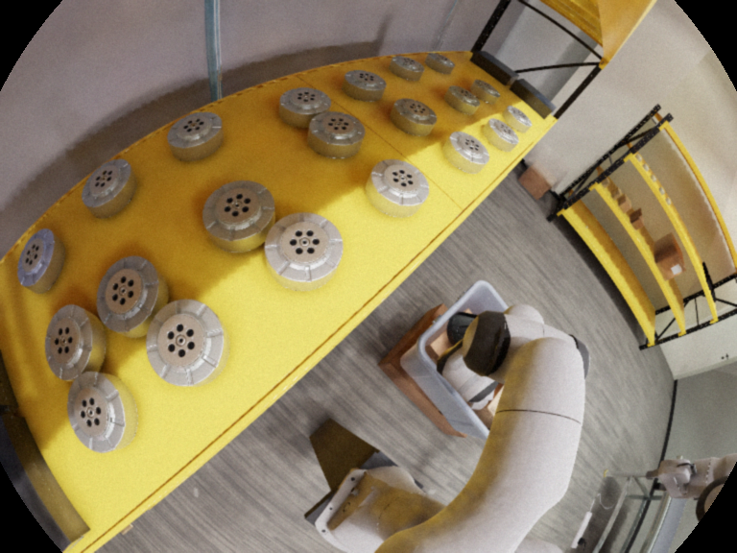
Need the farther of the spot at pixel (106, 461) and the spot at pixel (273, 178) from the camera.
The spot at pixel (273, 178) is the more distant one.
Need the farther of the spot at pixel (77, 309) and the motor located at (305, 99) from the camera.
The motor located at (305, 99) is the more distant one.
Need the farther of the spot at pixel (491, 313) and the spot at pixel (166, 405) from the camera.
The spot at pixel (491, 313) is the more distant one.
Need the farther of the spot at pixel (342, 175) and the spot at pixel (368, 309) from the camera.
The spot at pixel (342, 175) is the more distant one.
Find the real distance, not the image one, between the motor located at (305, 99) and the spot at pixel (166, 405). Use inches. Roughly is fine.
~20 inches
